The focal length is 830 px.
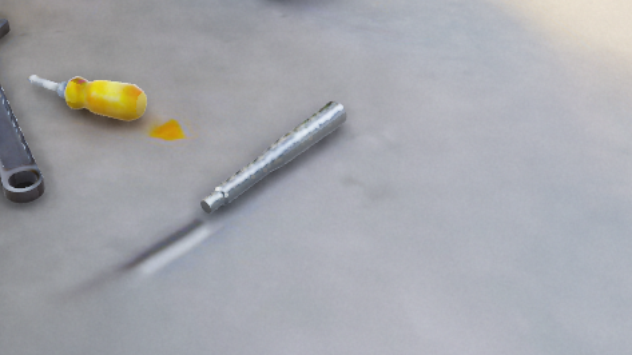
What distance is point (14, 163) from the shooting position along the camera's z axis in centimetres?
49.8

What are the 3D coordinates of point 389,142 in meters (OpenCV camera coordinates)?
(0.048, -0.023, 0.547)

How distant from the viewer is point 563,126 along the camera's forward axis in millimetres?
573

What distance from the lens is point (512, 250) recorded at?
18.64 inches

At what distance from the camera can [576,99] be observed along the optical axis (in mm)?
600

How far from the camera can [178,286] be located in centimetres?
43.7

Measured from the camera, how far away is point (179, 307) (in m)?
0.426

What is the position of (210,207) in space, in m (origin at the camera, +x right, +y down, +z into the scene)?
(-0.061, 0.017, 0.475)

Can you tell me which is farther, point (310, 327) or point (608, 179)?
point (608, 179)

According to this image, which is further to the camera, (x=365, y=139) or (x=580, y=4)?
(x=580, y=4)

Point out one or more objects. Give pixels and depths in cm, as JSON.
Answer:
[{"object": "silver socket bar", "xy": [336, 111], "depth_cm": 54.3}, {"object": "yellow handled screwdriver", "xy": [84, 95], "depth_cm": 54.0}]

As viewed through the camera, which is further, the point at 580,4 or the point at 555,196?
the point at 580,4

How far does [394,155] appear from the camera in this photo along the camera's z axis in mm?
536

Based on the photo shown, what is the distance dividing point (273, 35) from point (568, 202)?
0.869 feet

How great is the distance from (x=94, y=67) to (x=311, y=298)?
26.7 cm

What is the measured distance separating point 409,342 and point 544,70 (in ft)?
0.971

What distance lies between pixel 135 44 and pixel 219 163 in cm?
15.9

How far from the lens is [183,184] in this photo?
0.502 m
